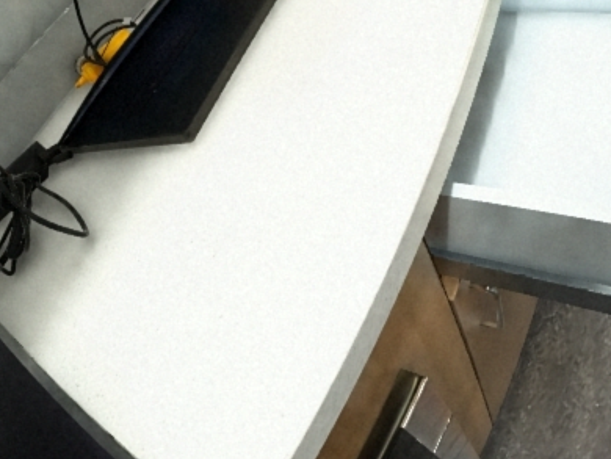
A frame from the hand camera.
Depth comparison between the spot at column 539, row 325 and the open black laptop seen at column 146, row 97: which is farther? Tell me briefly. The spot at column 539, row 325.
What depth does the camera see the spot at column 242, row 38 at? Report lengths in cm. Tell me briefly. Around 48.1 centimeters.
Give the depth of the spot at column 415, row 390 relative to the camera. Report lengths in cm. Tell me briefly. Maybe 36.1 centimeters.
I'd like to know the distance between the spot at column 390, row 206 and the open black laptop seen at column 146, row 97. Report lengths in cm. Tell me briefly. The distance is about 33.1 centimeters.
